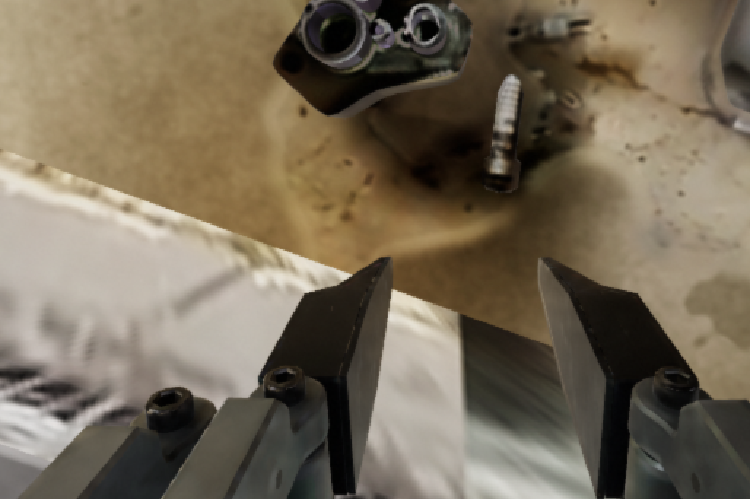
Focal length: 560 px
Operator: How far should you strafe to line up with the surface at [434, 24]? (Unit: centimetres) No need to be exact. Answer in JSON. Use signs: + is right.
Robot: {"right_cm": -1}
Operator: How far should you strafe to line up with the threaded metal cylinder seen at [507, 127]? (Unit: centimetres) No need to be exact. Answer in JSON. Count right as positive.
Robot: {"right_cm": 2}
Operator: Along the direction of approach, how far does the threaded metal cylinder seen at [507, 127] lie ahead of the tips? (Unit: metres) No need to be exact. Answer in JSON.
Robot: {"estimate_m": 0.13}
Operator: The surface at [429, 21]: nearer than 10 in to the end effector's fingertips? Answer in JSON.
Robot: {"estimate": true}
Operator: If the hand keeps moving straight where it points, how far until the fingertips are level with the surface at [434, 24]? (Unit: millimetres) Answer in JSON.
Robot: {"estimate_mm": 132}
